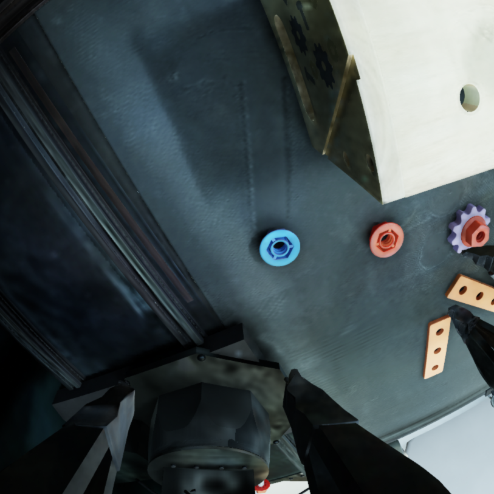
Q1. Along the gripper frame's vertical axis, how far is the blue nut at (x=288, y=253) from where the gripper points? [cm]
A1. Down: 3.7 centimetres

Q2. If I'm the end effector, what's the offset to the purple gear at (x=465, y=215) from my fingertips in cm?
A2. Right: 24.3 centimetres / up: 0.7 centimetres / forward: 16.7 centimetres

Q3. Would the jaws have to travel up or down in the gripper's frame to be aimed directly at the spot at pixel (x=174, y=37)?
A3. Up

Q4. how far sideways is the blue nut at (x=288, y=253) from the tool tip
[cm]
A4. Right: 6.5 centimetres

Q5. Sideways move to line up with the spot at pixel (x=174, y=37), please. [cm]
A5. Left: 2.7 centimetres

